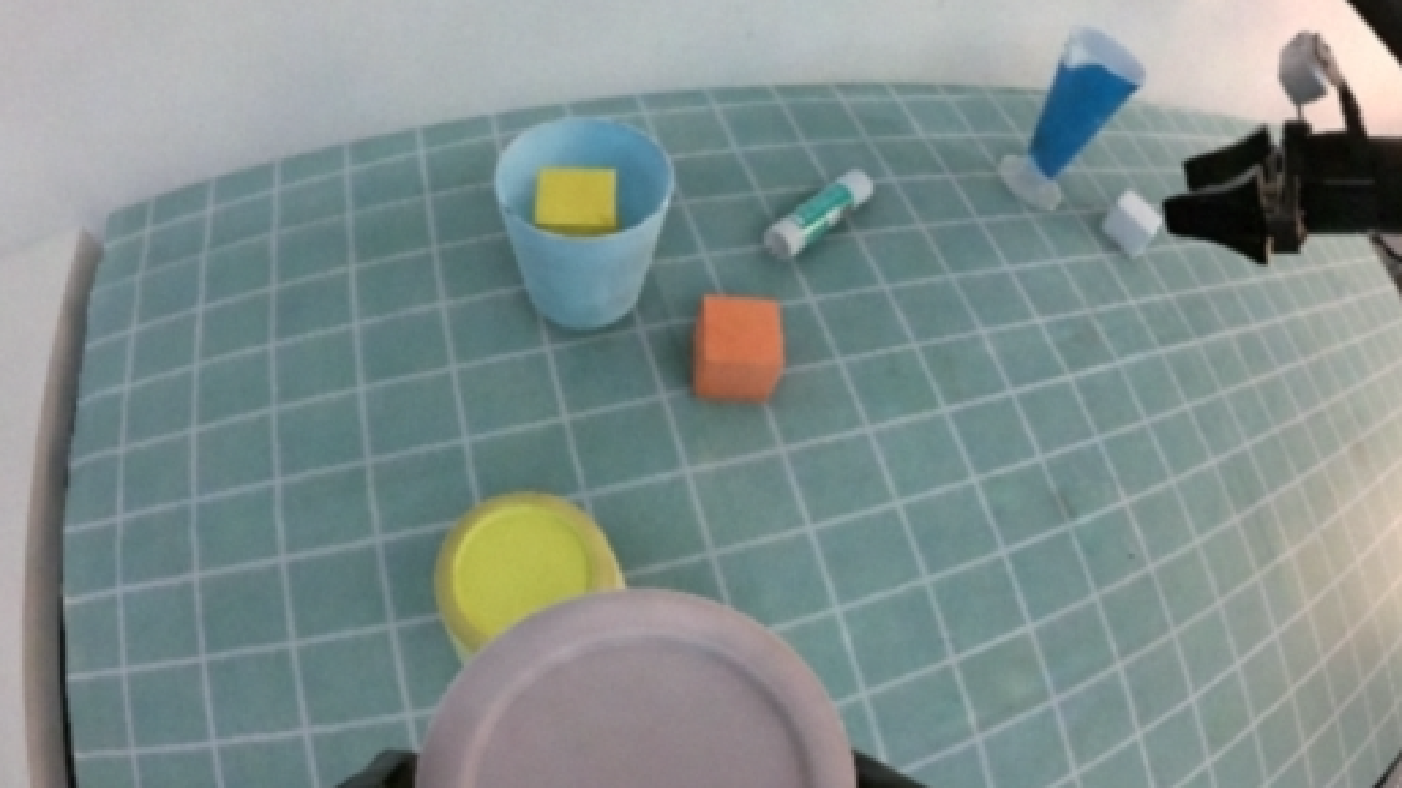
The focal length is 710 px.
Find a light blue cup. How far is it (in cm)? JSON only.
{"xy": [590, 287], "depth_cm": 30.1}
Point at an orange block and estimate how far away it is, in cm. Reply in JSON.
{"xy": [746, 334], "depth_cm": 30.6}
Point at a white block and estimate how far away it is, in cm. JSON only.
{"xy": [1127, 222], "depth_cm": 37.2}
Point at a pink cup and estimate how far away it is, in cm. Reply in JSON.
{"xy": [557, 762], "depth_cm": 7.9}
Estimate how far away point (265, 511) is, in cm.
30.3
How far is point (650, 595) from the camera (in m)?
0.090
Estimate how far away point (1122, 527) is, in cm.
30.7
